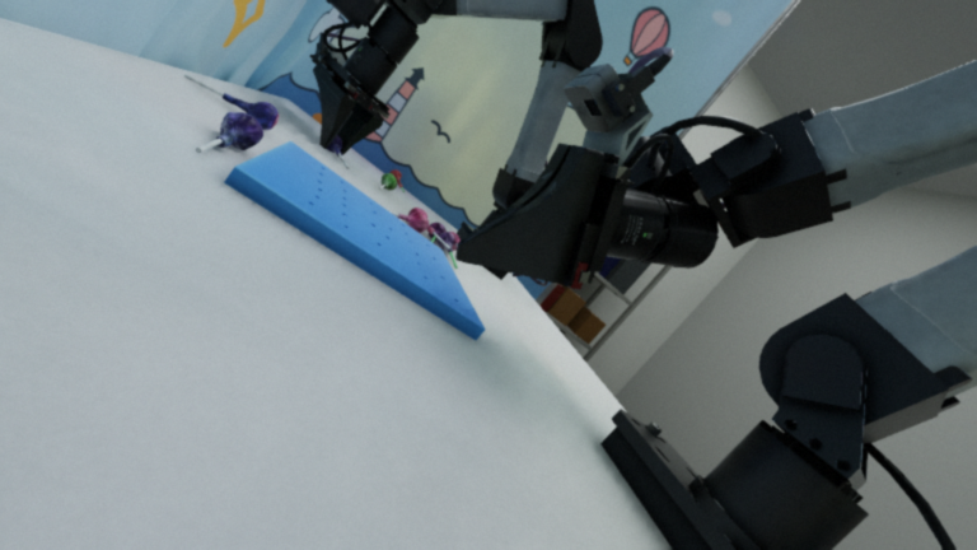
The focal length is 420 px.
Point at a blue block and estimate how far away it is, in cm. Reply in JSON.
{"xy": [410, 267], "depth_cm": 31.9}
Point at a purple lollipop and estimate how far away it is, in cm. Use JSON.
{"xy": [235, 134], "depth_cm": 29.3}
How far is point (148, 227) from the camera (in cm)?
15.4
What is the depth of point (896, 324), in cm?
22.1
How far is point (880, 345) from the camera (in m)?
0.222
